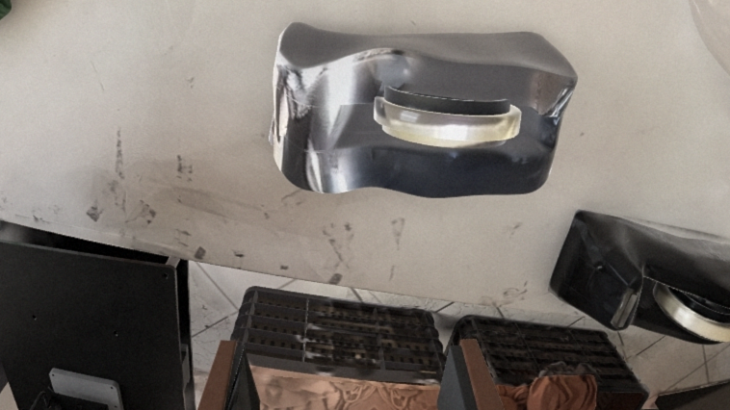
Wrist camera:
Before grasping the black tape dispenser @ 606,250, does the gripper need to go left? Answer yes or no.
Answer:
no
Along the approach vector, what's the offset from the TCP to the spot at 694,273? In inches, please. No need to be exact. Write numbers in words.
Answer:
six inches
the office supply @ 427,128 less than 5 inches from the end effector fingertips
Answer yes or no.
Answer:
no
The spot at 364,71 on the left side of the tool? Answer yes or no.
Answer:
no
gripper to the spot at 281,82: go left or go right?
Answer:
left
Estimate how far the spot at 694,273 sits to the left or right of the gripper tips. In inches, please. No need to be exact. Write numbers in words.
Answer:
eleven inches to the right
